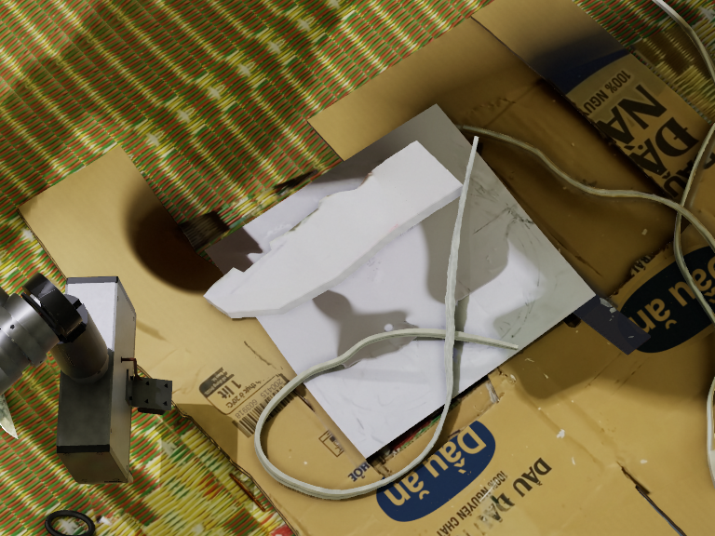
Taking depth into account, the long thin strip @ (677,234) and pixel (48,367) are 0.59 metres apart.
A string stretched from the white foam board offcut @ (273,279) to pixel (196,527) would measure 0.24 metres.
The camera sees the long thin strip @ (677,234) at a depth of 2.37 metres.
